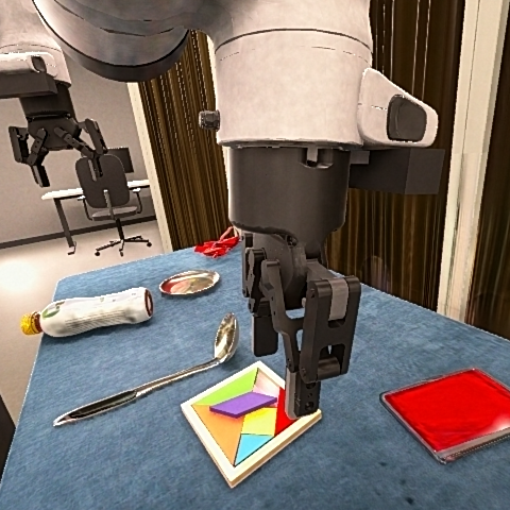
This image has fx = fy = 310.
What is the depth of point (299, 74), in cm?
14.0
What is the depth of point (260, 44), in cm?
14.0
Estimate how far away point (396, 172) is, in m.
0.178
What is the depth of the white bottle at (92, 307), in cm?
54.0
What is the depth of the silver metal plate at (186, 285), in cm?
69.8
